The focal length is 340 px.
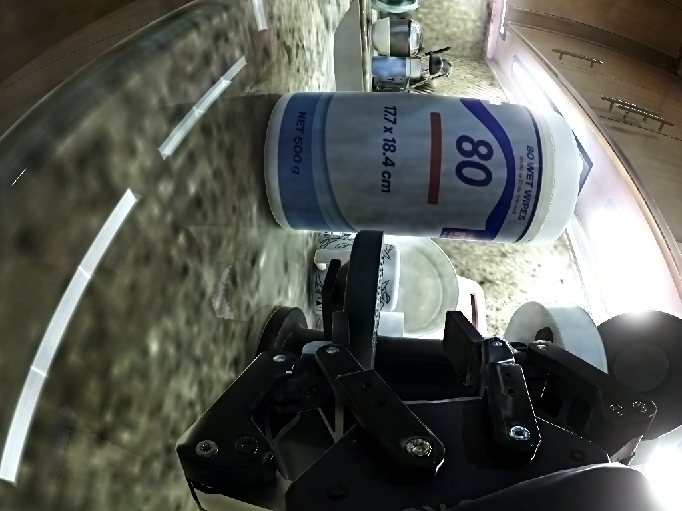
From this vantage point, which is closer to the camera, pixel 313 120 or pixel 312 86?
pixel 313 120

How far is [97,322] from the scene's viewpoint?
8.5cm

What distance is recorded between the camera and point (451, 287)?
57.8 centimetres

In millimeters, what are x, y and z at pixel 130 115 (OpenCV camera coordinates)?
(-68, -46, 91)

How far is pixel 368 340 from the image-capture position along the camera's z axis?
0.164 metres

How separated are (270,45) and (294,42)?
0.061 metres

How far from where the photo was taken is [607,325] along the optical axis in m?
0.262

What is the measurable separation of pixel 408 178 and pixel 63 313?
0.600 ft

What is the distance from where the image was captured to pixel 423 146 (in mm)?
193

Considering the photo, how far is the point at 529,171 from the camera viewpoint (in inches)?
7.27

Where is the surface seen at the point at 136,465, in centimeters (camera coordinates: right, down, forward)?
(-7.6, 7.8, 9.5)

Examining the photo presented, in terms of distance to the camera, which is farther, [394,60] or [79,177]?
[394,60]

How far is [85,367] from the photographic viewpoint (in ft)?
0.256

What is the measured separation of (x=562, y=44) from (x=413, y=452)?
1557 mm

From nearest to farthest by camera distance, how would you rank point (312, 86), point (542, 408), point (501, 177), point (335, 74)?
point (542, 408) < point (501, 177) < point (312, 86) < point (335, 74)

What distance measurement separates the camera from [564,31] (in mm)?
1105

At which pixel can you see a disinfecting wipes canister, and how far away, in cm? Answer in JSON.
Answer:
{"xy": [420, 155], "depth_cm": 19.4}

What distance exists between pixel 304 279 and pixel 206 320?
7.63 inches
